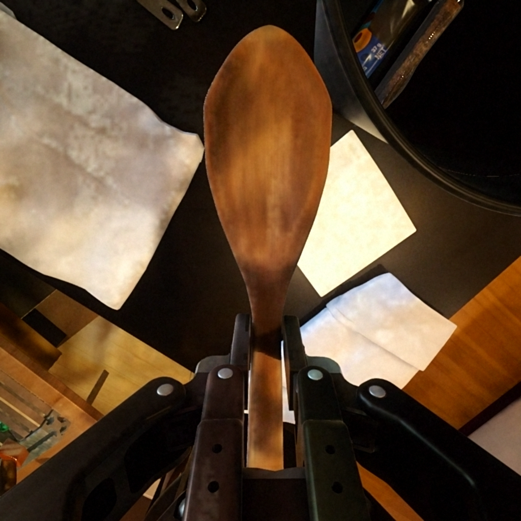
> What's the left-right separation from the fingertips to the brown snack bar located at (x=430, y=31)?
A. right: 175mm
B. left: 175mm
A
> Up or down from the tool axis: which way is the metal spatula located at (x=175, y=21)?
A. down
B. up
B
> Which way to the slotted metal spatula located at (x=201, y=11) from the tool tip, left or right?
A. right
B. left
B
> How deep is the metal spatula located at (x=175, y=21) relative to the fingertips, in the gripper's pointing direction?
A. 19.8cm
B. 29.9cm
B
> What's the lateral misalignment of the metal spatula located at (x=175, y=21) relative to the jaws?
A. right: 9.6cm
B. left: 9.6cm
B
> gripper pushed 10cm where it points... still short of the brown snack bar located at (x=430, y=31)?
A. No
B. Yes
B
